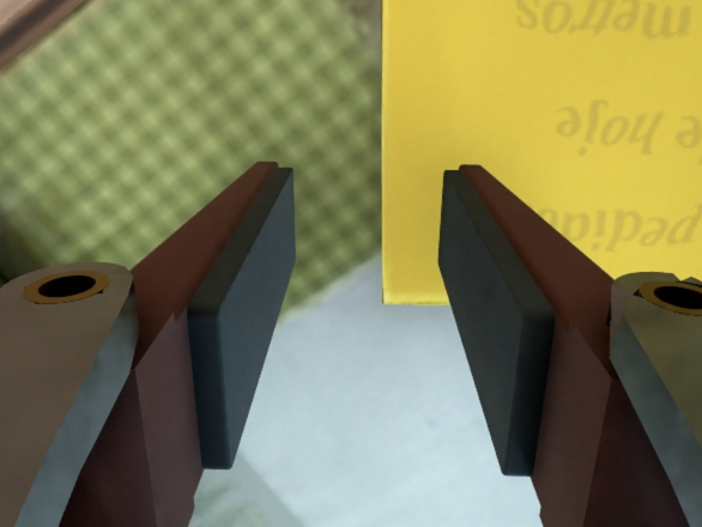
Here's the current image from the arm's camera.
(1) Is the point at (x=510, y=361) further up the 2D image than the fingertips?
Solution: no
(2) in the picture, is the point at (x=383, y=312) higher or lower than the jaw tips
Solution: lower
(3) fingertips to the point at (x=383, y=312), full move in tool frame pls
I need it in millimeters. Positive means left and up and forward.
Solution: (-4, -26, +11)
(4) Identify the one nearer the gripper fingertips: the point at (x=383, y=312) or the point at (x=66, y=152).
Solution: point at (x=383, y=312)
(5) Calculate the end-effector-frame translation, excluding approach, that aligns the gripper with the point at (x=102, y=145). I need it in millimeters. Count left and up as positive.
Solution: (+56, +11)
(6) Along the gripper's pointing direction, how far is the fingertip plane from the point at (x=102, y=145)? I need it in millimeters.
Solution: 13
